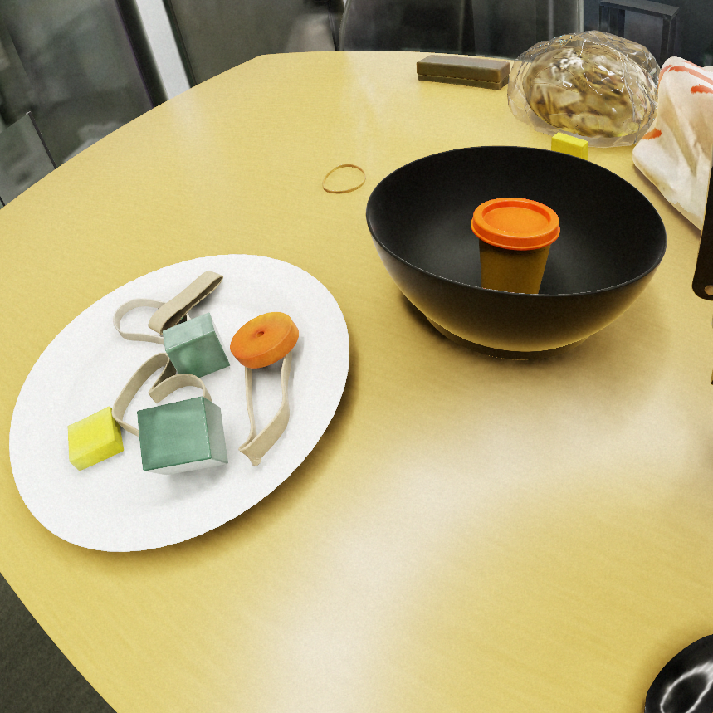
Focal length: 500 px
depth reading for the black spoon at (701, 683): 14 centimeters
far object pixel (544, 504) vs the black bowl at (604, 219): The black bowl at (604, 219)
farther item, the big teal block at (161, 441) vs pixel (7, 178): Pixel (7, 178)
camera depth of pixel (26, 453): 26 centimeters
